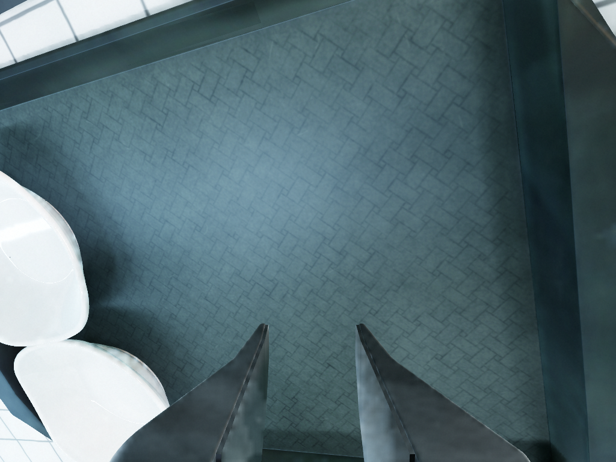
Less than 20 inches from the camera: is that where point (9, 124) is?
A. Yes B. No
A. Yes

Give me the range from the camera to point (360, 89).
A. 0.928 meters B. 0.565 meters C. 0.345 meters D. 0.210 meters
D. 0.210 meters

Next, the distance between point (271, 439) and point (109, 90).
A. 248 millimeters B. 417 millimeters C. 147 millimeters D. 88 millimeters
A. 248 millimeters

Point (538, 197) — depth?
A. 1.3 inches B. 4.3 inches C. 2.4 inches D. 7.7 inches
D. 7.7 inches

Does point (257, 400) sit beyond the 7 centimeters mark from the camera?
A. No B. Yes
B. Yes

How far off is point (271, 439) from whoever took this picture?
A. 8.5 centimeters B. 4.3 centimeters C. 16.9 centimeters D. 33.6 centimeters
D. 33.6 centimeters

